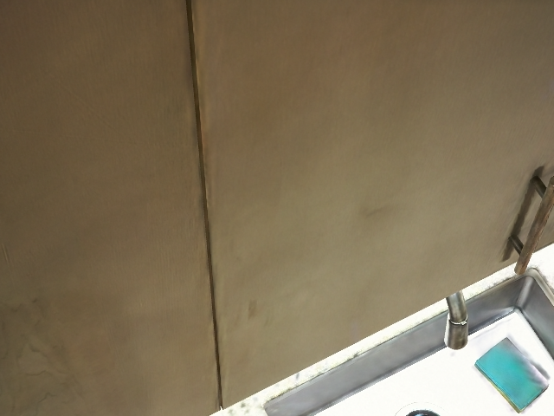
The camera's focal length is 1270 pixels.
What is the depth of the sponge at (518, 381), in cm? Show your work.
Real span ≈ 11.2 cm
Endpoints: (489, 350), (534, 399)
Span in pixels = √((534 - 489)² + (399 - 350)²) = 67 px
Depth = focal length × real span / span in pixels = 1270 × 11.2 / 67 = 212.3 cm
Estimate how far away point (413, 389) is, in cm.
216.9
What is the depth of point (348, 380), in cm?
211.9
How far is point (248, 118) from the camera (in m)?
0.903
